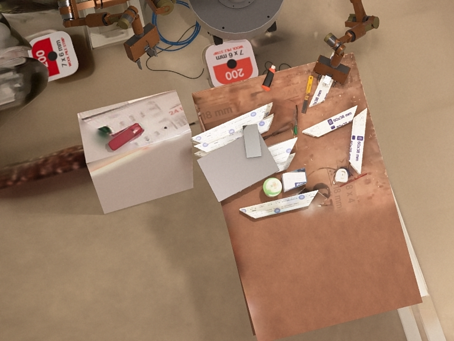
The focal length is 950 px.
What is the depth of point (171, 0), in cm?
418.3
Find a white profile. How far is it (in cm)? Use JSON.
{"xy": [339, 119], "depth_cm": 446.9}
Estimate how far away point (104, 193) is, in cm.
494.7
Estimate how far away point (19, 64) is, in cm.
524.5
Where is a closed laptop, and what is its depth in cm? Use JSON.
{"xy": [220, 174], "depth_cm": 438.0}
